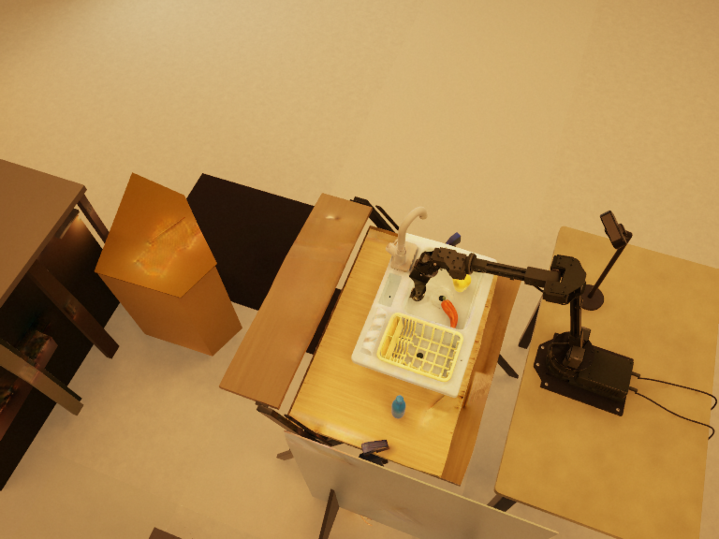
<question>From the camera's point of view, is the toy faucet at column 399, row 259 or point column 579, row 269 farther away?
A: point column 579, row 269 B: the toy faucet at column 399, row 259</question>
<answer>B: the toy faucet at column 399, row 259</answer>
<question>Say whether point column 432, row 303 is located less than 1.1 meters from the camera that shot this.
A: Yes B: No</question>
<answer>B: No</answer>
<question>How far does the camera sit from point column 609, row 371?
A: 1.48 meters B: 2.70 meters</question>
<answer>A: 1.48 meters</answer>
